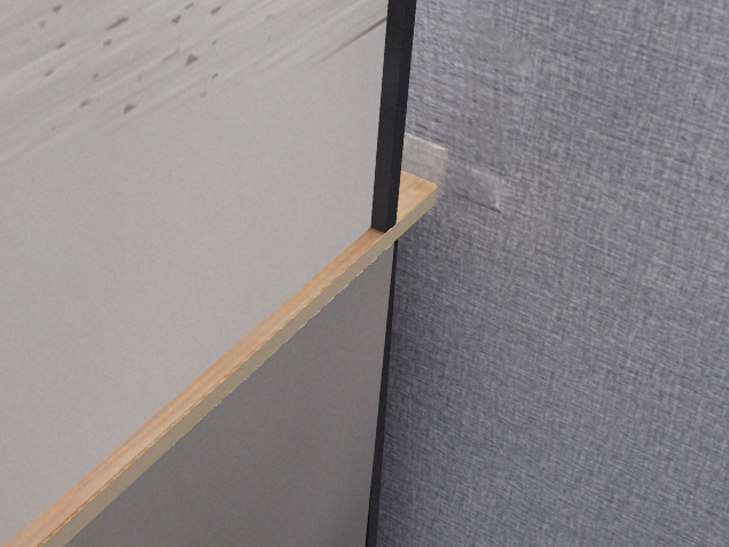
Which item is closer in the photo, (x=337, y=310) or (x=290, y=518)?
(x=337, y=310)

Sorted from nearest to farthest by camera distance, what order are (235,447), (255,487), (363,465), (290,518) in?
1. (235,447)
2. (255,487)
3. (290,518)
4. (363,465)

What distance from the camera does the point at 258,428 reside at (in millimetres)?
598

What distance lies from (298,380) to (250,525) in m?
0.086

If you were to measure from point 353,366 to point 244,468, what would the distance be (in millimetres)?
101

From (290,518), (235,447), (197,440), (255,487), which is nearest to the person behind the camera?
(197,440)

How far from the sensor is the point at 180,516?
56.2 cm

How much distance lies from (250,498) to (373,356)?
11.8 centimetres

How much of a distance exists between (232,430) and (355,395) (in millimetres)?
134

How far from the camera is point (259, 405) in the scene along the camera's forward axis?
58.8cm

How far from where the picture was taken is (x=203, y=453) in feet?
1.826

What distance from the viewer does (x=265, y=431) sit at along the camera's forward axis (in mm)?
606

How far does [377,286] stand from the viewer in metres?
0.659

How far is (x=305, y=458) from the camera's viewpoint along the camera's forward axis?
66.5 centimetres

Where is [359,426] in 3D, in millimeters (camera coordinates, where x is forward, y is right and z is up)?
(719, -3, -92)

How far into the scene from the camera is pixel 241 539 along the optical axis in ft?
2.076

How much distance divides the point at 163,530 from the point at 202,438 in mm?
46

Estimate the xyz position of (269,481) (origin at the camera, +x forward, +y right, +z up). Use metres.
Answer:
(0.635, -0.050, -0.110)

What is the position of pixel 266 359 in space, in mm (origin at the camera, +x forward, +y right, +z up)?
(575, -47, -41)

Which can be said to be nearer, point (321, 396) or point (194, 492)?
point (194, 492)

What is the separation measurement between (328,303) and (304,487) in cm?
12.9

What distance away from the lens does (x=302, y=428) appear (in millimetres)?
645

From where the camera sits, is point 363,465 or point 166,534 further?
point 363,465
